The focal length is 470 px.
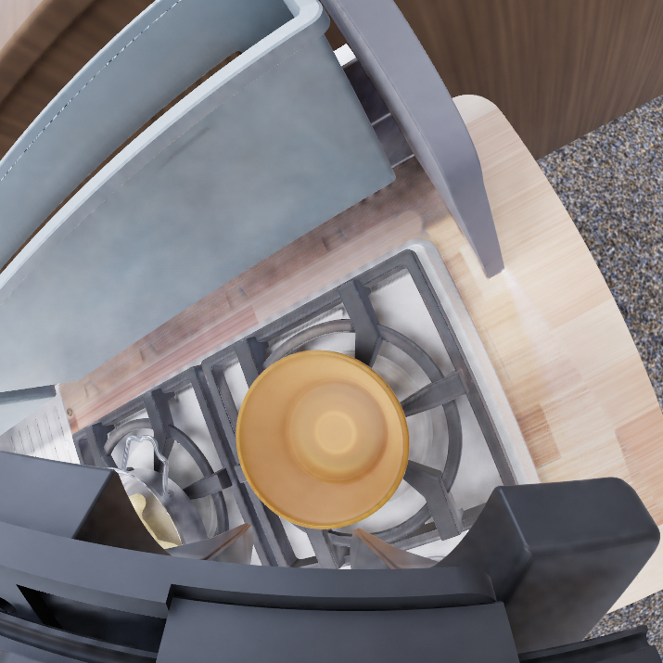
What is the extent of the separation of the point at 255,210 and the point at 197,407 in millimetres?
152

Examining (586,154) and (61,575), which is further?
(586,154)

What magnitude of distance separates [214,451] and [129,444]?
5.3 cm

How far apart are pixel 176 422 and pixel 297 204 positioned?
17.1cm

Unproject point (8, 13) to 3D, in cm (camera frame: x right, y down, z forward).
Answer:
(-19.0, -19.2, 18.7)

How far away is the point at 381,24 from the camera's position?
83 millimetres

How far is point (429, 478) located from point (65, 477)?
182 millimetres

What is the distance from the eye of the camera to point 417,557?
98 millimetres

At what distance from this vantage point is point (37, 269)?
13.0 centimetres

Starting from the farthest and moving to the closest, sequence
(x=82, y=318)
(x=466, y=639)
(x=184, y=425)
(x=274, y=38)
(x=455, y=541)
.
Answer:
1. (x=184, y=425)
2. (x=455, y=541)
3. (x=82, y=318)
4. (x=274, y=38)
5. (x=466, y=639)

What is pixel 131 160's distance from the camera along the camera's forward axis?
103 mm

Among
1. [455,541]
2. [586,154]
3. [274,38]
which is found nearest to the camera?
[274,38]

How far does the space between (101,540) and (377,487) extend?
166 millimetres

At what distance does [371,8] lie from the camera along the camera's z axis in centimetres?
8.1

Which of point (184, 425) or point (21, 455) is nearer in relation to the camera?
point (21, 455)

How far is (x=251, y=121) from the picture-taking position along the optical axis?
0.12 meters

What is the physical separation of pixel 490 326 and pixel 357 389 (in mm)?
76

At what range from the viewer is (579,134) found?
26.16 inches

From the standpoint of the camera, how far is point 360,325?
0.718ft

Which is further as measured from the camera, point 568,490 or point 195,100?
point 195,100

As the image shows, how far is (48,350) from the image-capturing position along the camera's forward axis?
0.20 metres

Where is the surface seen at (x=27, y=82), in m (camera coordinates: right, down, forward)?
(-0.190, -0.159, 0.223)

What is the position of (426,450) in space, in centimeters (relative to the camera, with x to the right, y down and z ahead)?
(4.7, 5.8, 22.2)
